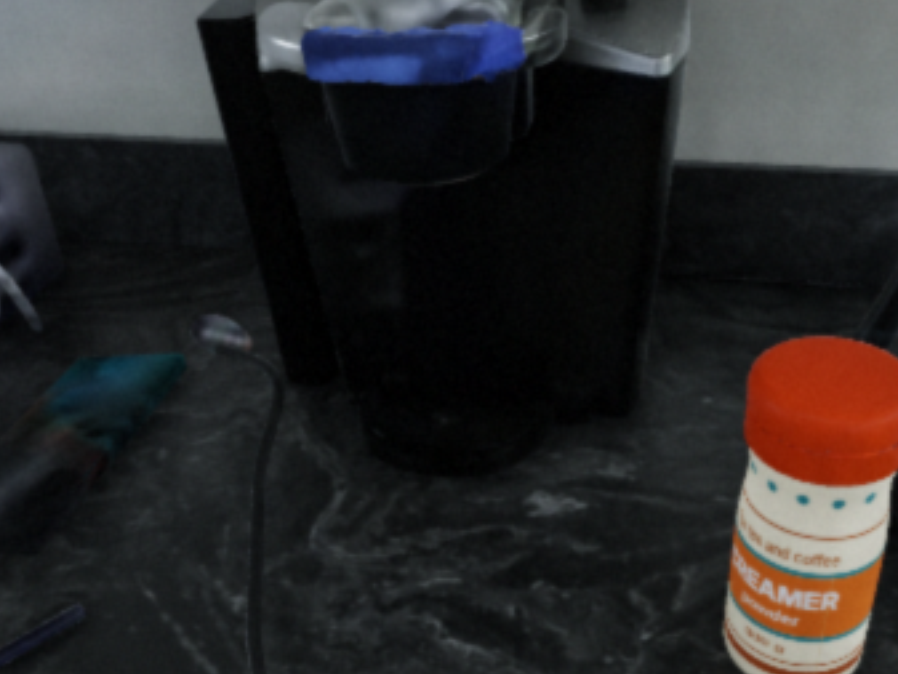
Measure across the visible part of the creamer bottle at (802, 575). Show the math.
True span ≈ 6.9 cm
Opposite edges: (730, 563), (876, 589)
Span in the image = √((876 - 730)² + (589 - 563)²) = 148 px
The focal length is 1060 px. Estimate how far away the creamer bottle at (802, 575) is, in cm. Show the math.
Depth = focal length · true span / span in the image = 1060 · 6.9 / 148 = 49.4 cm
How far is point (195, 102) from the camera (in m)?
0.919
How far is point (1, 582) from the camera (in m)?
0.616
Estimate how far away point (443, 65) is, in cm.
47.2
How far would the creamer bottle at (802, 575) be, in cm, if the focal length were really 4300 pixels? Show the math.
Depth = focal length · true span / span in the image = 4300 · 6.9 / 148 = 200.5 cm
